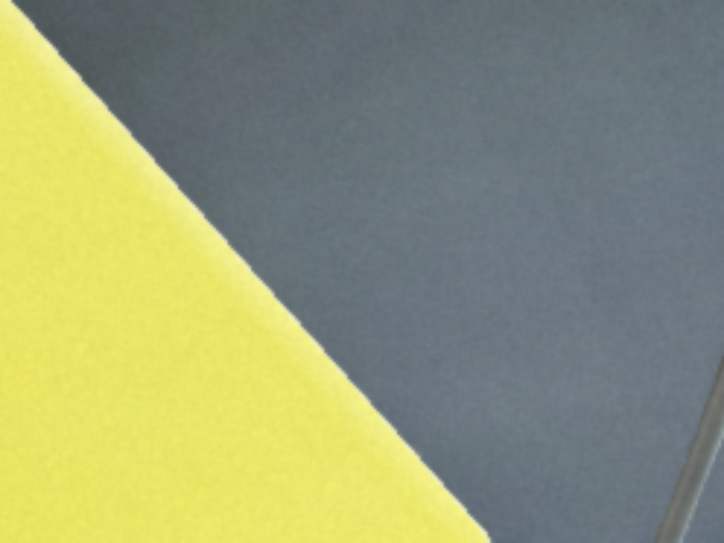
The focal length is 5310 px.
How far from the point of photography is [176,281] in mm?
383

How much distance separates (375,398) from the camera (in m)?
0.432

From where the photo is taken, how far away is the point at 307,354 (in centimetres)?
37.7

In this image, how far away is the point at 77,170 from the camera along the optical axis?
0.391m

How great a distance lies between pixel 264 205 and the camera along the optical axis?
1.467 ft

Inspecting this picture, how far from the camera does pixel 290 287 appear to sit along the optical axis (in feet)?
1.447

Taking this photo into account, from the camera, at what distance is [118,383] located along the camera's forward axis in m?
0.377

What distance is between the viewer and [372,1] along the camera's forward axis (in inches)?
18.17

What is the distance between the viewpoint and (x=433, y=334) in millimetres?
436
